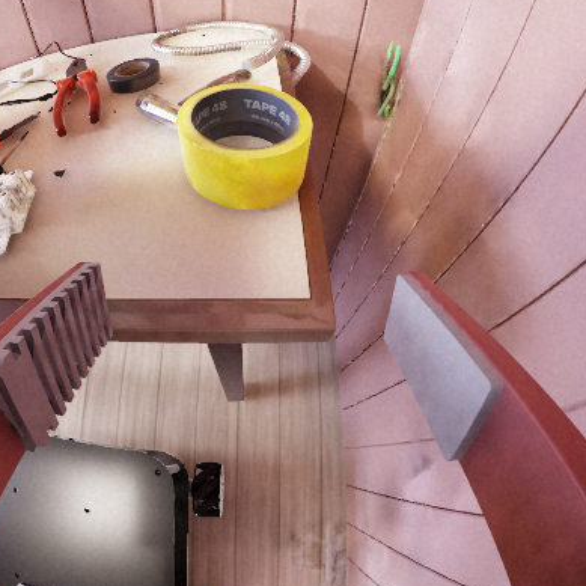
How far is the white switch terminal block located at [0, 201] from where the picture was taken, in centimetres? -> About 18.2 cm
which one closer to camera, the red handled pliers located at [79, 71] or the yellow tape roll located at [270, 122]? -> The yellow tape roll
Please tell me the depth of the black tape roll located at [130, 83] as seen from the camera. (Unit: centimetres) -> About 28.8 cm
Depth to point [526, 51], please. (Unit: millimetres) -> About 229 mm
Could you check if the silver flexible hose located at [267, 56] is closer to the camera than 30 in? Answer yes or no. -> Yes
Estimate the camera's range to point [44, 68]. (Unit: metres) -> About 0.327 m
